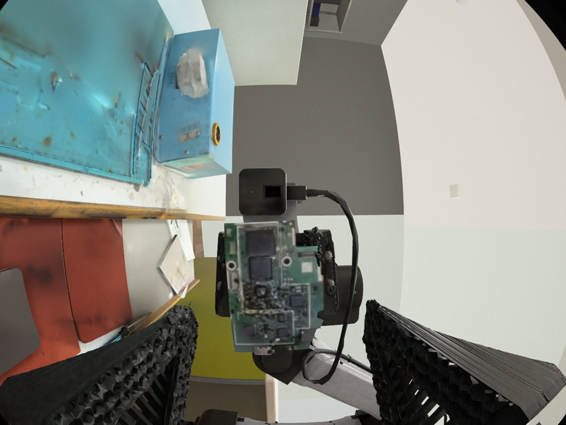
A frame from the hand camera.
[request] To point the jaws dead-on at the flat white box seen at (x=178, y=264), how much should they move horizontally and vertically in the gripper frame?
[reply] left: 210mm and down: 183mm
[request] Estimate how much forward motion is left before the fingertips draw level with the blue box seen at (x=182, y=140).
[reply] 244mm
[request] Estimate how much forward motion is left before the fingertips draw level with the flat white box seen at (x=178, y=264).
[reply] 339mm
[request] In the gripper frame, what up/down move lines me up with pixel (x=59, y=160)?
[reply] up: 68mm
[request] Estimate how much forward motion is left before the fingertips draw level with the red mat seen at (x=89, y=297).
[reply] 93mm
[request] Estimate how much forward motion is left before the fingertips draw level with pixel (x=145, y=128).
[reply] 216mm
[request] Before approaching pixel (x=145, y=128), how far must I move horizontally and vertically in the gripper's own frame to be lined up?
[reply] left: 171mm and up: 90mm
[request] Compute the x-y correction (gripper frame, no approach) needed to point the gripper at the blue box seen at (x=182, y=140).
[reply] left: 128mm and up: 69mm
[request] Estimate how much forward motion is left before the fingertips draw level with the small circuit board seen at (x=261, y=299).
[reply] 19mm
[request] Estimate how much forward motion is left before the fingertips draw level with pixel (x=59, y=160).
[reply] 65mm
